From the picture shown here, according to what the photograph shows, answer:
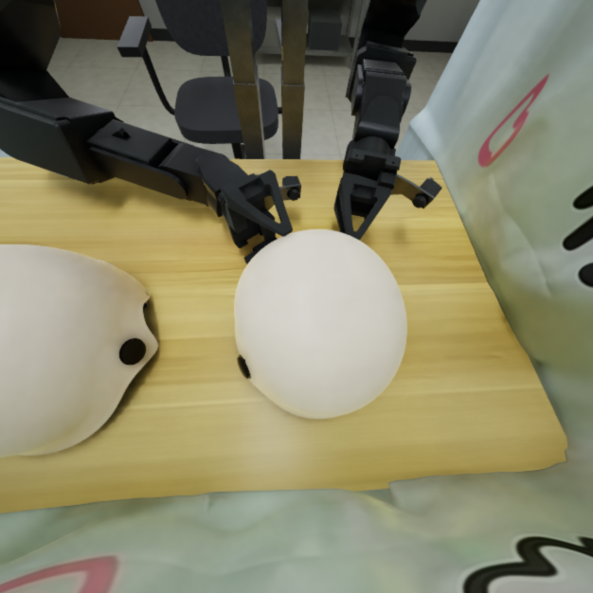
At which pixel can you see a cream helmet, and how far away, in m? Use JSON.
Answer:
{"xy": [332, 357], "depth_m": 0.185}

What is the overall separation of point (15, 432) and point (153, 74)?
4.415 feet

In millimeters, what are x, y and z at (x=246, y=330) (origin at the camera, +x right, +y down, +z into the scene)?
(-49, 33, 207)

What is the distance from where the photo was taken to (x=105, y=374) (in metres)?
0.236

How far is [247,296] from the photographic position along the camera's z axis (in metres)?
0.208

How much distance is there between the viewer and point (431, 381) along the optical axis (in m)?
0.307

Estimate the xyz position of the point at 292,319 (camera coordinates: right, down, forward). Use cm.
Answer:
(-0.4, 2.1, 18.5)

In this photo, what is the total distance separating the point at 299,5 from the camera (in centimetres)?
32.6

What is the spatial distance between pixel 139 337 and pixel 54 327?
8.7 centimetres

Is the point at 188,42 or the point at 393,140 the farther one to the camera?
the point at 188,42

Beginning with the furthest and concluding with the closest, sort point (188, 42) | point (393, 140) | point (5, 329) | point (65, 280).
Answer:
point (188, 42) > point (393, 140) > point (65, 280) > point (5, 329)

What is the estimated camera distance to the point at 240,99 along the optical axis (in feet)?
1.402

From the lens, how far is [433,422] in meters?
0.286

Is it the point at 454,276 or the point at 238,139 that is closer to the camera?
the point at 454,276

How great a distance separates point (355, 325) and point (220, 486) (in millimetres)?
256

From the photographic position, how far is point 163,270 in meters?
0.358

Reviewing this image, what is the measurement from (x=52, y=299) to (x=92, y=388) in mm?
102

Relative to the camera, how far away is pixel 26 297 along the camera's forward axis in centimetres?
19.1
